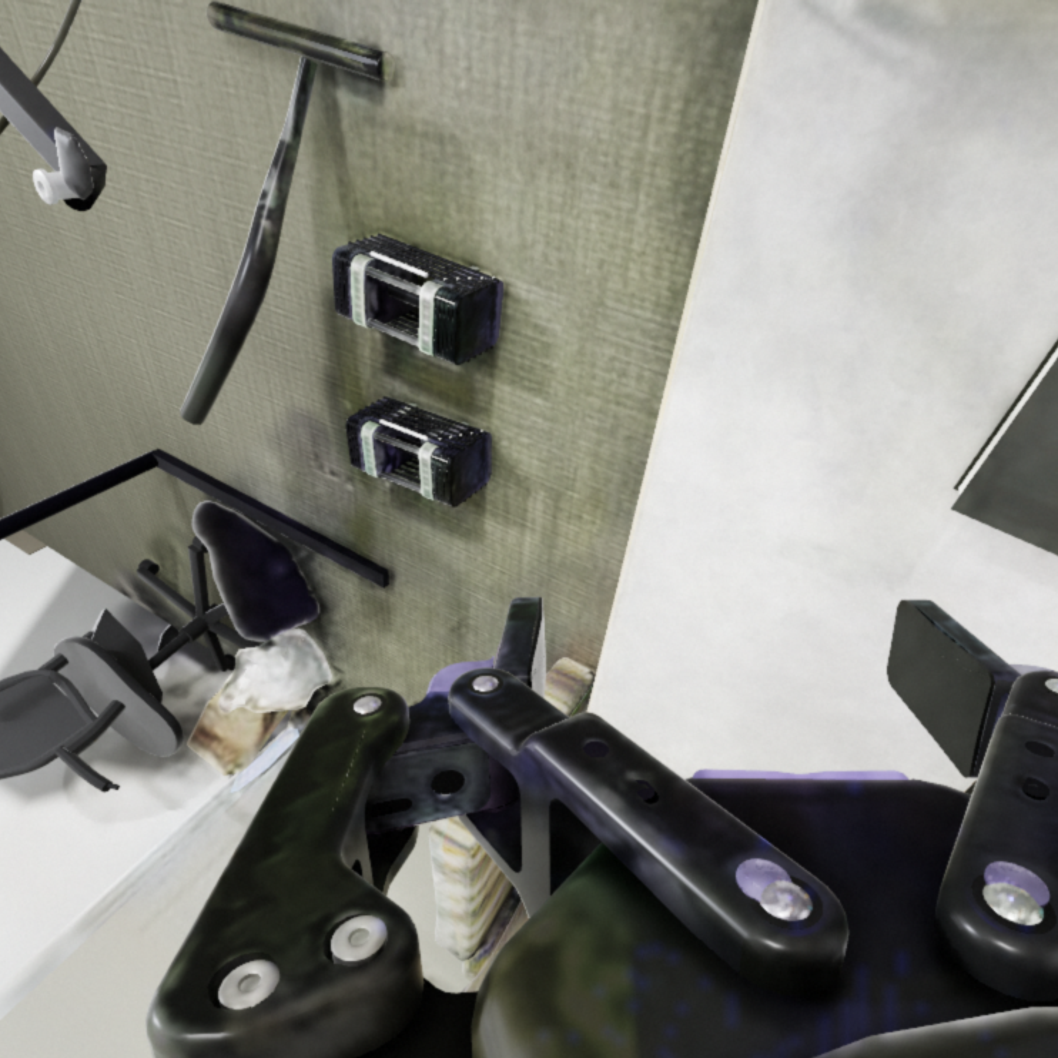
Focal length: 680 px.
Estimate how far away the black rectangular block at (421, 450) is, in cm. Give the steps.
True size ≈ 35.7 cm
Opposite edges: (346, 423), (490, 476)
Size in pixels = √((490 - 346)² + (476 - 423)²) = 153 px
Depth = focal length × true size / size in pixels = 680 × 35.7 / 153 = 158.7 cm
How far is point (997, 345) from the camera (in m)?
0.65
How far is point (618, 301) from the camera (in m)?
1.29
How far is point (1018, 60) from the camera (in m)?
0.54
